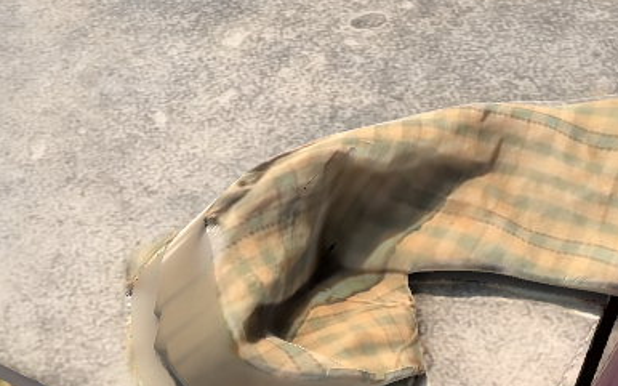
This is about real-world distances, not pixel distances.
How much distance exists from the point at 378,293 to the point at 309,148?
76 millimetres

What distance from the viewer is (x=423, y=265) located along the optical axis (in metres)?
0.43

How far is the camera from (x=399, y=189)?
0.44 meters

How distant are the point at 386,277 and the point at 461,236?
0.04 metres

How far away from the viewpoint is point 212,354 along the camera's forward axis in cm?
38.7

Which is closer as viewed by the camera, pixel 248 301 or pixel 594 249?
pixel 248 301

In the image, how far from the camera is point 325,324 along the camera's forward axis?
41.4 centimetres

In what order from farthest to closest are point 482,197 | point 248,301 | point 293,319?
1. point 482,197
2. point 293,319
3. point 248,301

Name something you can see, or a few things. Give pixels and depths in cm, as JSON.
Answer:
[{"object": "checked cloth", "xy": [343, 215], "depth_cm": 44.3}]

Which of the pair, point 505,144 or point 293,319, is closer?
point 293,319

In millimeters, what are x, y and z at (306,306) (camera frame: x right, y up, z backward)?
(-1, -52, -422)

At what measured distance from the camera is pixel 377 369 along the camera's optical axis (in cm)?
38.7

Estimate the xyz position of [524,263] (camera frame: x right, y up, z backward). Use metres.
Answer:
(0.100, -0.033, -0.427)

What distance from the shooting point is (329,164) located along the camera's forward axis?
41.1cm

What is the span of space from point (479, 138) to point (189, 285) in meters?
0.16

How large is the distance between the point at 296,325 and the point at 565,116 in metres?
0.17

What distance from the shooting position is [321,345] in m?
0.40

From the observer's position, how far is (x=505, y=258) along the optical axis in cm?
42.7
